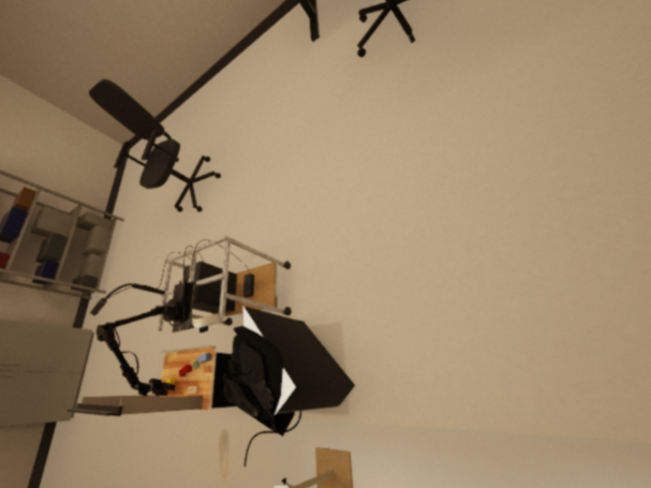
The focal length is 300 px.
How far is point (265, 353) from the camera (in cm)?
121.0
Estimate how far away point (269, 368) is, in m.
1.178
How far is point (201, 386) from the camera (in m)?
1.358
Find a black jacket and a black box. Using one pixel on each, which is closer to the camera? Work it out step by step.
Black jacket: at (262, 402), depth: about 113.0 cm
Black box: at (304, 360), depth: about 133.7 cm
Compare the depths: 113.0 < 133.7
Answer: black jacket
